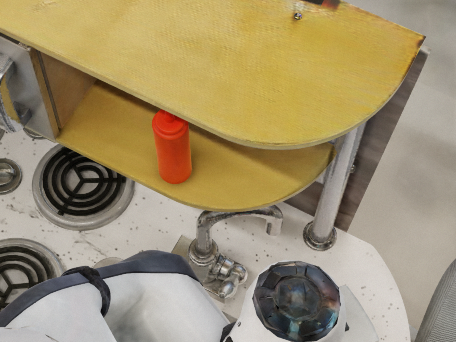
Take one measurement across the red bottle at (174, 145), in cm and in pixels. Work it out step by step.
Real span: about 3.4 cm
Opposite edges: (155, 147), (190, 145)
Span in pixels = sqrt((190 - 155)^2 + (147 - 145)^2) = 35 px
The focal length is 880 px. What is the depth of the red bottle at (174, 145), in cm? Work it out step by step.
Distance from the camera = focal length * real span / span in pixels = 880 * 3.4 / 35 = 85.5 cm
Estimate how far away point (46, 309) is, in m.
0.535
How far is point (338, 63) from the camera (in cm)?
76.2
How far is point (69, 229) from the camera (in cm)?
113.6
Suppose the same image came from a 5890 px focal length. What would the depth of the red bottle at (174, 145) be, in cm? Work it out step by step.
Distance from the camera = focal length * real span / span in pixels = 5890 * 3.4 / 35 = 572.2 cm
